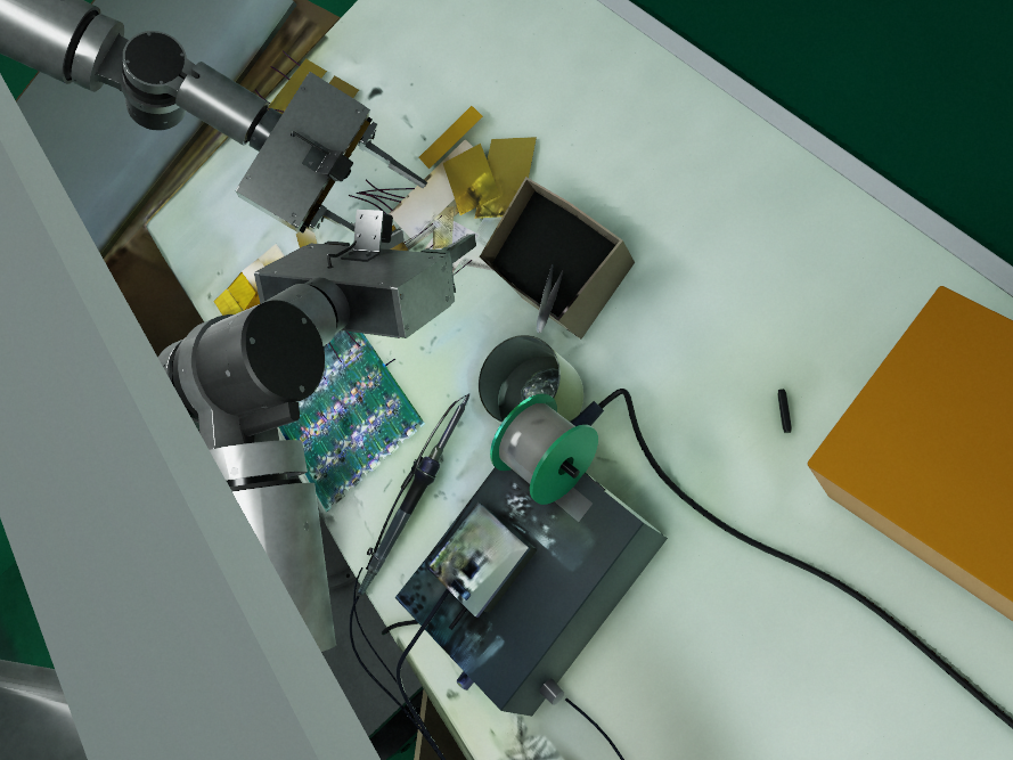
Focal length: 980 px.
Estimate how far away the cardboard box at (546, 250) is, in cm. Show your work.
Physical size ~ 14.0 cm
Edges: (501, 219), (611, 296)
Size in pixels = sqrt((611 - 501)**2 + (296 - 219)**2) = 134 px
Depth = focal length * physical size / size in pixels = 980 * 14.0 / 134 = 102.4 cm
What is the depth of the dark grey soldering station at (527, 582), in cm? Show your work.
Physical size ~ 19.6 cm
Edges: (461, 669), (602, 485)
Size in pixels = sqrt((602 - 461)**2 + (669 - 485)**2) = 232 px
Depth = focal length * physical size / size in pixels = 980 * 19.6 / 232 = 82.8 cm
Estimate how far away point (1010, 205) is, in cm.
83.7
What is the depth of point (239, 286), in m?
1.20
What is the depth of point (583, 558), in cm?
81.2
